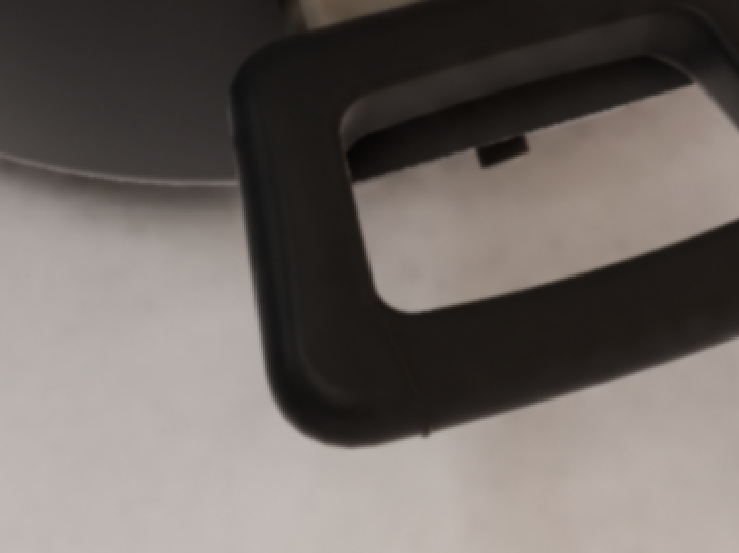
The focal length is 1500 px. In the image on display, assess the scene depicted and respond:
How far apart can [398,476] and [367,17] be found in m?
0.099

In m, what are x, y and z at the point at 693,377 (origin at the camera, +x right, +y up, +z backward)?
(0.057, -0.018, -0.260)

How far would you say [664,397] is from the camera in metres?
0.259

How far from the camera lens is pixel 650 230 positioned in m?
0.271

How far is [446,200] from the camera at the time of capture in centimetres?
27.3

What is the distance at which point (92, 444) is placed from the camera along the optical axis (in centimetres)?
25.7

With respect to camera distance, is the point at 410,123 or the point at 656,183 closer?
the point at 410,123

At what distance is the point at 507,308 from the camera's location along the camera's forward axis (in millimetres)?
159

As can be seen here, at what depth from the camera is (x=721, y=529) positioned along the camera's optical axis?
25.1 centimetres

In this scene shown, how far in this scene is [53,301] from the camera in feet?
0.875

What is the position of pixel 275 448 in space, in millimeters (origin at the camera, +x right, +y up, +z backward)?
(-16, -29, -257)

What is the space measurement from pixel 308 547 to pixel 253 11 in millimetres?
92

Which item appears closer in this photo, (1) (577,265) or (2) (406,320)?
(2) (406,320)

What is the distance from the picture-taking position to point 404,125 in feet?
0.604

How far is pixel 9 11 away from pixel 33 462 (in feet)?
0.270

